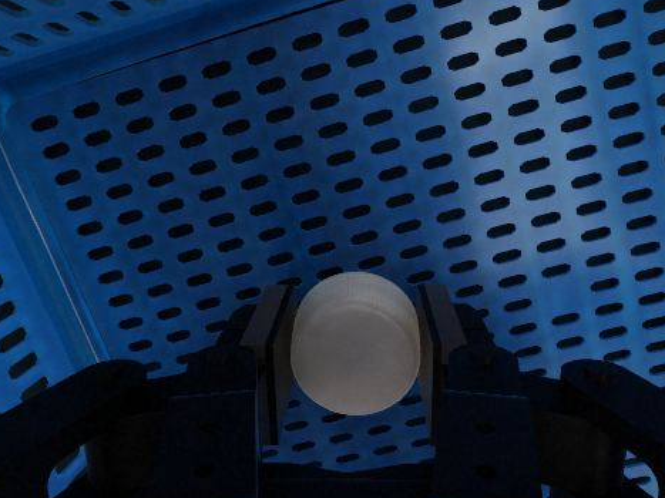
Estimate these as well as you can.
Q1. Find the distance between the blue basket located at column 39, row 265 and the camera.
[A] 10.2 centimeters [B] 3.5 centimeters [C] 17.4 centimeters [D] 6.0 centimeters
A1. C

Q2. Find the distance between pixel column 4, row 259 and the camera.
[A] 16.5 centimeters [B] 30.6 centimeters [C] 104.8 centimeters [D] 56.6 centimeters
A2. A

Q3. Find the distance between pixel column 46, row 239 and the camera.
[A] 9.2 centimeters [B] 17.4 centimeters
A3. B

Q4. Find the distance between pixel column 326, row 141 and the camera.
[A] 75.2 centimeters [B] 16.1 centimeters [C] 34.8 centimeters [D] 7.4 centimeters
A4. B

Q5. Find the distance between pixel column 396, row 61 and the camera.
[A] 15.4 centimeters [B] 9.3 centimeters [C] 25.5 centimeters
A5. A

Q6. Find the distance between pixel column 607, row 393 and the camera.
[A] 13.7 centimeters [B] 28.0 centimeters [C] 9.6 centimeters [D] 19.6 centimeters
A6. C

